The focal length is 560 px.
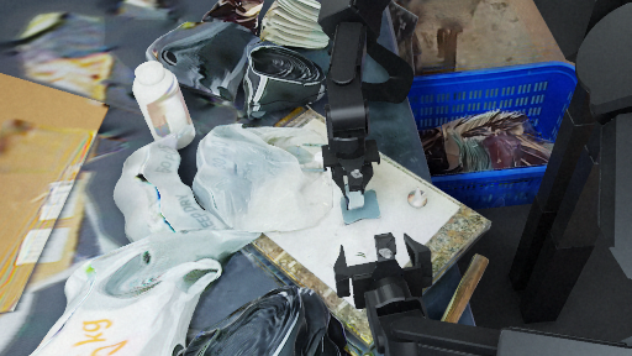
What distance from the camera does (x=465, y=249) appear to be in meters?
1.010

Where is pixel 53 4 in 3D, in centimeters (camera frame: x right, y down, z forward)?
(-79.9, -52.8, 170.9)

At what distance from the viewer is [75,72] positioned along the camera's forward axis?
4.849ft

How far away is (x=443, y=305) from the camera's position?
96.0 cm

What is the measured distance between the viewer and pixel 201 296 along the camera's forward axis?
101.3 cm

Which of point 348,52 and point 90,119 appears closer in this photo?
point 348,52

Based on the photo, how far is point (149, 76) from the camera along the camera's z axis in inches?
44.09

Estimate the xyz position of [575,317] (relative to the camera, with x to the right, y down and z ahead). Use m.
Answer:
(0.666, 0.356, 1.439)

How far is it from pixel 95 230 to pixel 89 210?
0.058 meters

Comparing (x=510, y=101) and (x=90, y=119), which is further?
(x=510, y=101)

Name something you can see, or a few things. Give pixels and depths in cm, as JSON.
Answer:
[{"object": "white plastic bag", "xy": [115, 305], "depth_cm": 94.2}, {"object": "translucent plastic bag", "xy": [245, 181], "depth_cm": 108.7}, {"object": "white bottle", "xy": [163, 121], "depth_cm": 118.2}, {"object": "granite stone slab", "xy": [442, 250], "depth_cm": 100.4}]

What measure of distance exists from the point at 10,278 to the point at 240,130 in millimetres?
525

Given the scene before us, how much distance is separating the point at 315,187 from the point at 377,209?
0.138m

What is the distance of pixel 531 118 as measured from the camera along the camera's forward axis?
2.050m

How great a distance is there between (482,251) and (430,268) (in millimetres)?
813

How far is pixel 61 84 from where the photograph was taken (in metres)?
1.450

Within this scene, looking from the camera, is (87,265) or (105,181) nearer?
(87,265)

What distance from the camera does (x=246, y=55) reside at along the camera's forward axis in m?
1.324
